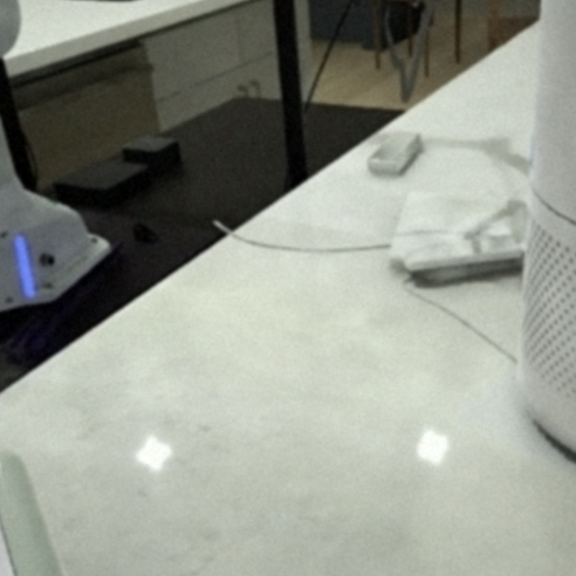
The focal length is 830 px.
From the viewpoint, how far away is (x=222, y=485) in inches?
22.48

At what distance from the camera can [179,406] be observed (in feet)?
2.157

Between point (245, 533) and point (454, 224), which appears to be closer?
point (245, 533)

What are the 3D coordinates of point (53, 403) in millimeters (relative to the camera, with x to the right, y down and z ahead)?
(-184, 92, 678)

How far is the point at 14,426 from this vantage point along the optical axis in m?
0.656

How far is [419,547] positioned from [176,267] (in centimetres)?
74.1

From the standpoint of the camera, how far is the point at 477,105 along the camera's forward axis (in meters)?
1.290

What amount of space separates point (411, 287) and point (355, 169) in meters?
0.328

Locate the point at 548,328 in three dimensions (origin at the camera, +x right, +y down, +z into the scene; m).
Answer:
(0.172, 0.027, 0.535)

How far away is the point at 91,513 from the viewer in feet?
1.838

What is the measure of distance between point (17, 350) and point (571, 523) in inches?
27.09

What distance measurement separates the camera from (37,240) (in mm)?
1046

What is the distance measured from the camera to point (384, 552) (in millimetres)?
502

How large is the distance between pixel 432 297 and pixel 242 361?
0.194m

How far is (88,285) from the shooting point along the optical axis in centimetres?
114.0

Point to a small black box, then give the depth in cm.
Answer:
[166,163], 154.9 cm
